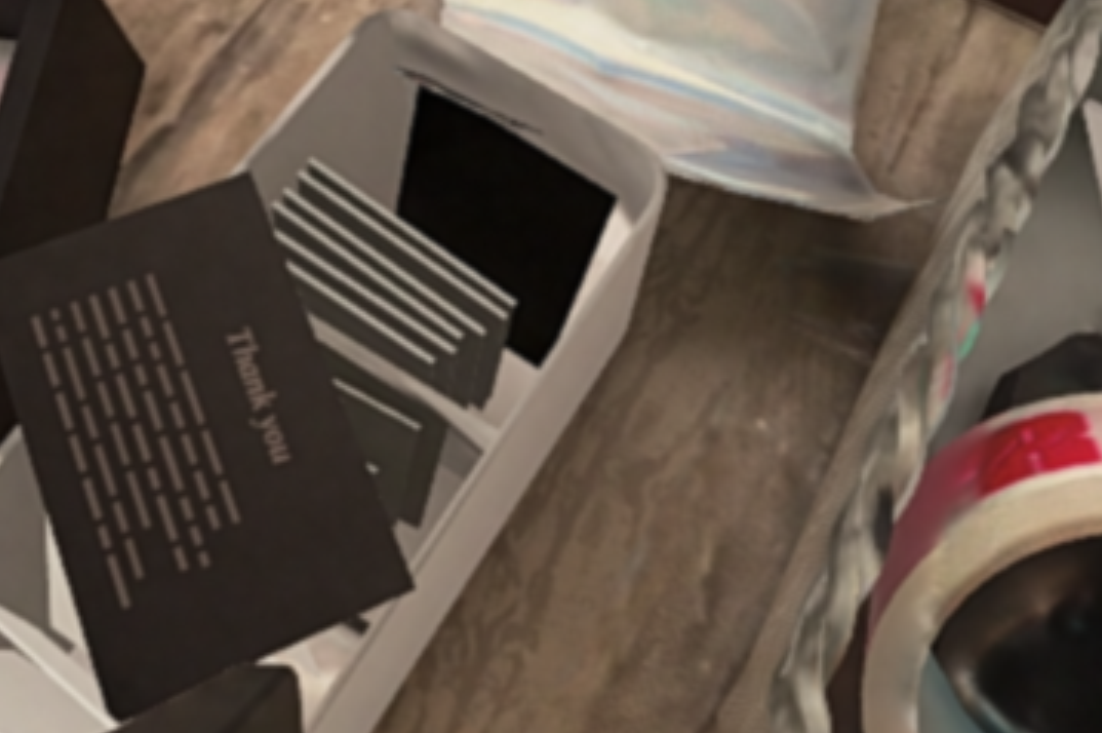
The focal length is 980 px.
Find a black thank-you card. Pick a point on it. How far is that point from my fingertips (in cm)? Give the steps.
Where the fingertips would meet: pixel (749, 731), depth ≈ 7.4 cm
Black thank-you card: pixel (155, 337), depth ≈ 18.4 cm
Forward = object depth − fingertip depth = 18.4 − 7.4 = 11.0 cm
Right of the fingertips ≈ -9.7 cm
Down from the fingertips ≈ -3.0 cm
Distance = √(forward² + right² + down²) = √(11.0² + (-9.7)² + (-3.0)²) = 15.0 cm
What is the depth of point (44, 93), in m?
0.25
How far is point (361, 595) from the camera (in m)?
0.17
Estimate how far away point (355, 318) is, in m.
0.21
